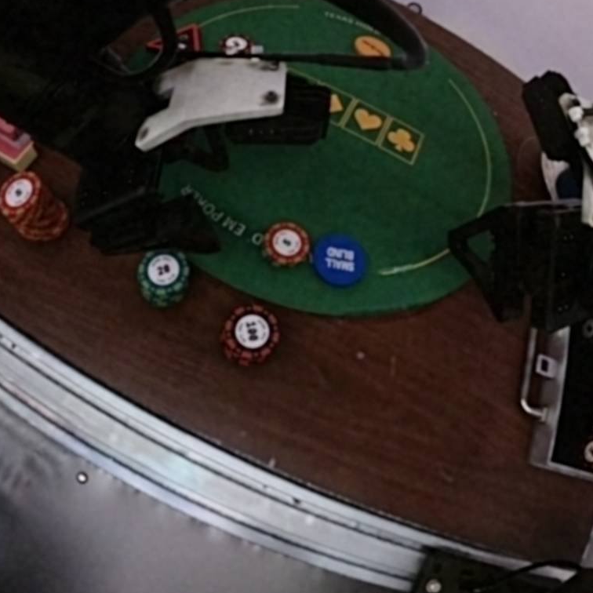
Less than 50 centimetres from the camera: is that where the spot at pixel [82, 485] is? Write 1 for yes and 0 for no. 1
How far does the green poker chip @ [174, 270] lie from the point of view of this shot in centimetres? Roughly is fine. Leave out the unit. 30
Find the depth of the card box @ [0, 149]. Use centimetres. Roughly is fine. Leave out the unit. 31
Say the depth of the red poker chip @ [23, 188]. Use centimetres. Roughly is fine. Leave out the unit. 26
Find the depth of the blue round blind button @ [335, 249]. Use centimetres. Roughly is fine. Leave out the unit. 36
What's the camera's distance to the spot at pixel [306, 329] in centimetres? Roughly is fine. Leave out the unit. 34
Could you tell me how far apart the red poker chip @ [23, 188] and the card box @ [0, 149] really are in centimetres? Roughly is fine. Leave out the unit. 12
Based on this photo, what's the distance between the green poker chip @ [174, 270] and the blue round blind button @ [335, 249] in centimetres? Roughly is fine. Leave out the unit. 14
